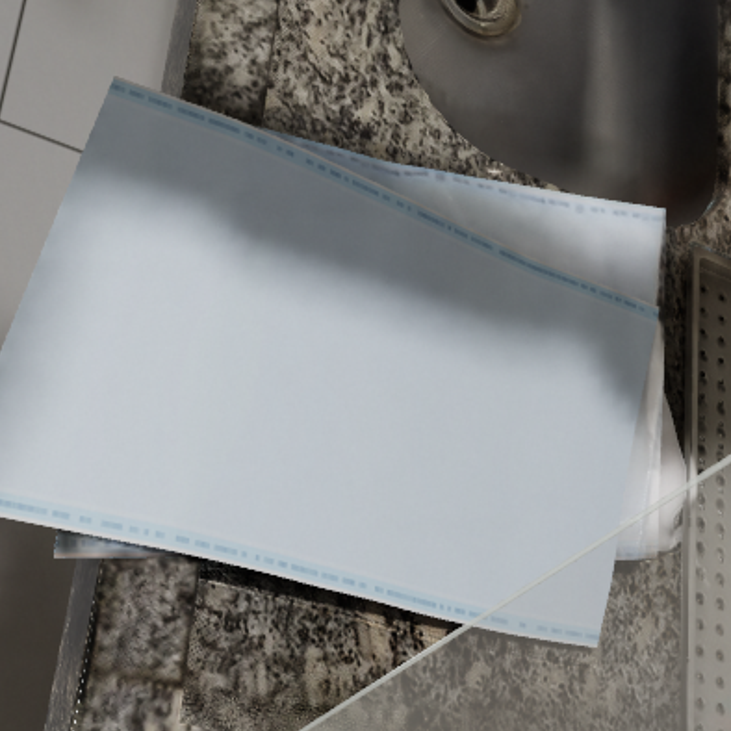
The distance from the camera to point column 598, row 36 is 1.171 m.
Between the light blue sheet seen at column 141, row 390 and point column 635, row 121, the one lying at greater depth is point column 635, row 121.
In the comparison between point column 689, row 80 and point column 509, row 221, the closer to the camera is point column 509, row 221.
